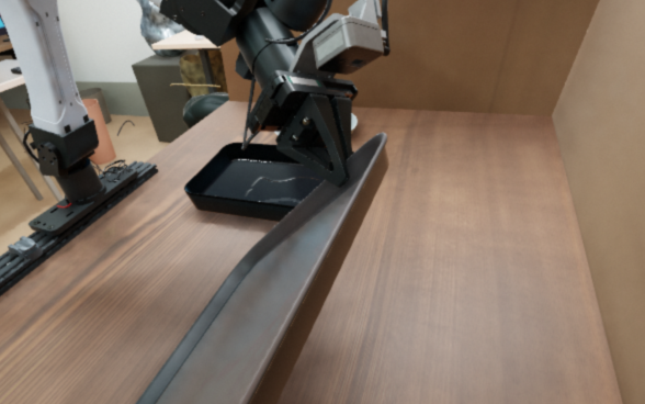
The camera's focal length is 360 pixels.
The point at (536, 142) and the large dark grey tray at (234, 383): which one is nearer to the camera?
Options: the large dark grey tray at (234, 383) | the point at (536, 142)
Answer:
the large dark grey tray at (234, 383)
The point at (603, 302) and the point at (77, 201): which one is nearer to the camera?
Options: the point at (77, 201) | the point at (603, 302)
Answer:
the point at (603, 302)
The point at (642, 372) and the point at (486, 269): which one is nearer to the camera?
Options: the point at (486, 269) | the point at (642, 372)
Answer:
the point at (642, 372)
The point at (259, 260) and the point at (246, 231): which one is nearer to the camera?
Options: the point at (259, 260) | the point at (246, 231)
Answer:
the point at (259, 260)
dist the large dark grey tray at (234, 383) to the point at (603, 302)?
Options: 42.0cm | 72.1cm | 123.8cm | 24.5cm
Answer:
42.0cm
